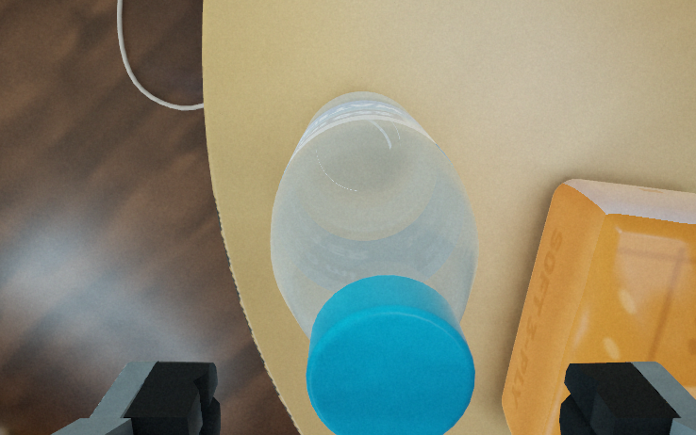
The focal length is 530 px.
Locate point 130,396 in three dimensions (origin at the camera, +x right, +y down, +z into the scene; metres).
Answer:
(-0.034, 0.028, 0.083)

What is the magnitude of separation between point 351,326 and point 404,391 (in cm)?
1.6

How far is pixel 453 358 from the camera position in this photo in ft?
0.309

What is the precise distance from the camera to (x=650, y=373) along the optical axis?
3.49 inches

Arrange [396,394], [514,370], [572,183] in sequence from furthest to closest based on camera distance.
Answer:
1. [514,370]
2. [572,183]
3. [396,394]

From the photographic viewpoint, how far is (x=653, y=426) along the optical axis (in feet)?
0.259

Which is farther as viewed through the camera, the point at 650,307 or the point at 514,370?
the point at 514,370

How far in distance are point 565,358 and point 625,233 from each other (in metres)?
0.074

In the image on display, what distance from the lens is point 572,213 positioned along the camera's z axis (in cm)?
28.1

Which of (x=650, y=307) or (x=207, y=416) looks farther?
(x=650, y=307)

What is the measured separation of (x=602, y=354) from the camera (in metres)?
0.275

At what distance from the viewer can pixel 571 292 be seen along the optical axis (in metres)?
0.276

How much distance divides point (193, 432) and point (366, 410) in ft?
0.103

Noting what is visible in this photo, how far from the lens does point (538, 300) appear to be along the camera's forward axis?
30.8cm

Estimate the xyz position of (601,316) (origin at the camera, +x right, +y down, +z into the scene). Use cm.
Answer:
(12.8, 5.0, 26.8)

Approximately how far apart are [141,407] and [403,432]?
4.7 cm

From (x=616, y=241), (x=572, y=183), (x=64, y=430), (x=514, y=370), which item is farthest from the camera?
(x=514, y=370)

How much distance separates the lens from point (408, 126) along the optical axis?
18.2 centimetres

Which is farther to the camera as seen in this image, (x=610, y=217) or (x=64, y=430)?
(x=610, y=217)

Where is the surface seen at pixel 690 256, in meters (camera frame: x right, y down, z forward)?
(0.166, 0.019, 0.257)

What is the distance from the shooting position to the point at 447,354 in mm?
94
